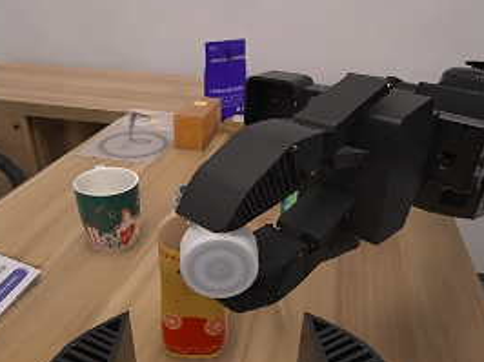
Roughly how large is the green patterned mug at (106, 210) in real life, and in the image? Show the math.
Real span ≈ 12.4 cm
Edge pixels: (106, 167), (106, 251)
Span in the image = 251 − 167 = 84 px
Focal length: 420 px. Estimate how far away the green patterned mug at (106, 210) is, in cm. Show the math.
Distance = focal length × real span ÷ span in the image = 420 × 12.4 ÷ 84 = 62.0 cm
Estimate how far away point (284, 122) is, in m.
0.186
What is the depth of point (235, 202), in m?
0.151
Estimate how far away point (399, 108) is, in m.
0.211
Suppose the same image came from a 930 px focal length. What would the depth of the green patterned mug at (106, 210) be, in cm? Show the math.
Distance = focal length × real span ÷ span in the image = 930 × 12.4 ÷ 84 = 137.3 cm
